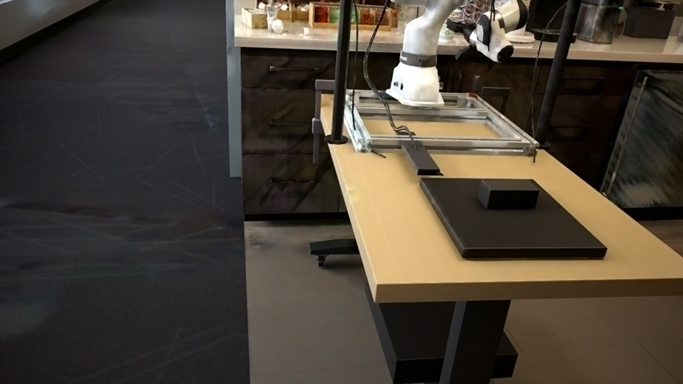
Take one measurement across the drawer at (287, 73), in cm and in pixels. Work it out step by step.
Physical span ≈ 15.2 cm
Edges: (287, 87), (289, 49)
Span in the image = √((289 - 287)² + (87 - 49)²) = 38 px
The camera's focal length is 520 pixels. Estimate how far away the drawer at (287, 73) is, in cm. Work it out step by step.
Depth = focal length × physical span / span in the image = 520 × 15.2 / 38 = 208.0 cm
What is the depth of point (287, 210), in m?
2.360
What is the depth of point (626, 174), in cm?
256.5
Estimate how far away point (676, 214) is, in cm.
277.6
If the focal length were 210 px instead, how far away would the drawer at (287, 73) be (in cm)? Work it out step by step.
Depth = focal length × physical span / span in the image = 210 × 15.2 / 38 = 84.0 cm
